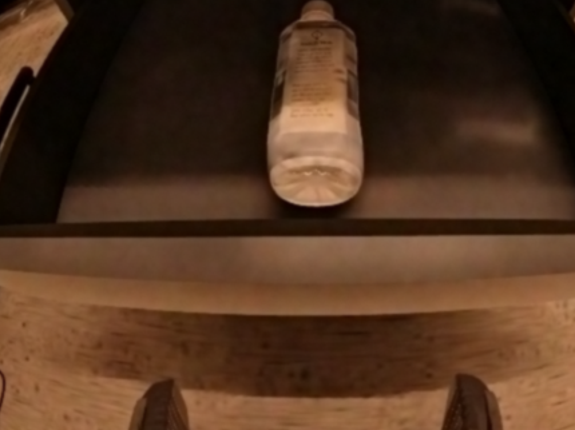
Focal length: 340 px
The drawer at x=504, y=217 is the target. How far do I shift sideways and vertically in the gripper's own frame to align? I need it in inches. Right: 5.9 in; up: 1.7 in.
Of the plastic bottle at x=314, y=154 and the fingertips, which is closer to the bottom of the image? The fingertips.
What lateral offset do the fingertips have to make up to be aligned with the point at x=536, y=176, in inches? Right: 7.6 in.
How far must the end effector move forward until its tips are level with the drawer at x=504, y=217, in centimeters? 12.3 cm.
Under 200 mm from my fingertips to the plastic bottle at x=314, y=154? Yes.
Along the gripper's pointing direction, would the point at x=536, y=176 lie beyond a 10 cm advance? Yes.
